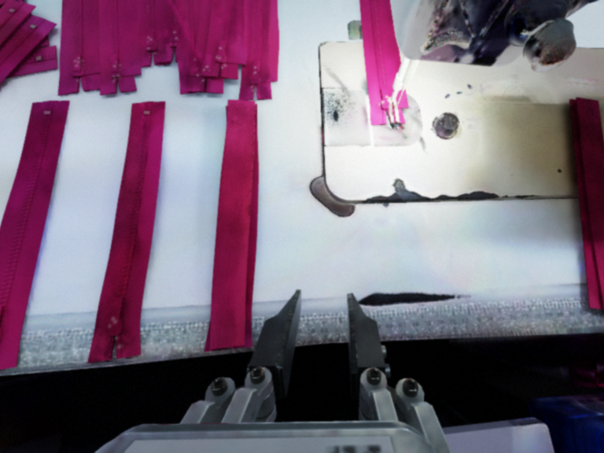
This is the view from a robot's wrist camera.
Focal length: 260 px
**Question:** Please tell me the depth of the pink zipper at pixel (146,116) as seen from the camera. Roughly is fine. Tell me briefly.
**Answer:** About 0.26 meters.

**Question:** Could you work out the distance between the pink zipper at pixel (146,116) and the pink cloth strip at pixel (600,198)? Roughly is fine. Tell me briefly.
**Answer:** ~0.41 meters

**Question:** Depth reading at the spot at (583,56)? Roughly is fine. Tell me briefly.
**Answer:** Somewhere near 0.25 meters.

